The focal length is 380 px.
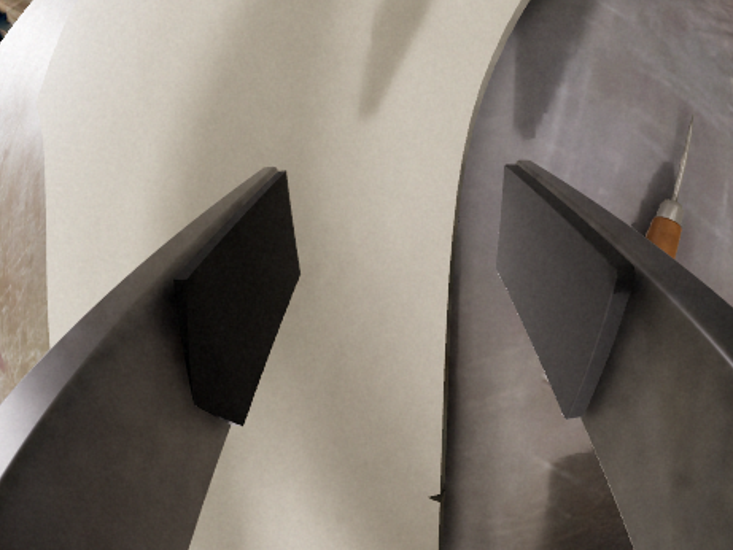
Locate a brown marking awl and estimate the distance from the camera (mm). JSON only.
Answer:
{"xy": [662, 236], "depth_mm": 93}

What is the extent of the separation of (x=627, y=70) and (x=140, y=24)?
28.8cm

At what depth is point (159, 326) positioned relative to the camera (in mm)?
40

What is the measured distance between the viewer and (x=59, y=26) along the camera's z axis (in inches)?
11.12

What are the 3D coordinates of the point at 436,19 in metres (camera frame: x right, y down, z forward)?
(0.026, -0.097, 0.120)

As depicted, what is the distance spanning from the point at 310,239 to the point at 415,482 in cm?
9.7

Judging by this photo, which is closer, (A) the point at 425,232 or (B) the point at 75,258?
(A) the point at 425,232

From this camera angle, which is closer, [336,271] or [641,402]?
[641,402]

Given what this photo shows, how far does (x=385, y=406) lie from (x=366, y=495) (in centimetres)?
4.0

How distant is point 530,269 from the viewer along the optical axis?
0.227 ft

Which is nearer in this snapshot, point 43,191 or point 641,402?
point 641,402

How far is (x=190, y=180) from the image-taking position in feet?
0.52

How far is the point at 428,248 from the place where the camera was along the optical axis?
12.2 centimetres

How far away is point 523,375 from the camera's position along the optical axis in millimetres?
120

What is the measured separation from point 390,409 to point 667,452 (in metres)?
0.10

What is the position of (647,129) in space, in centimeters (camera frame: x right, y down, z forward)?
(10.2, -5.0, 10.3)

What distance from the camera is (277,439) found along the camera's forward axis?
0.467 feet

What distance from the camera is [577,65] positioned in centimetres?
11.1
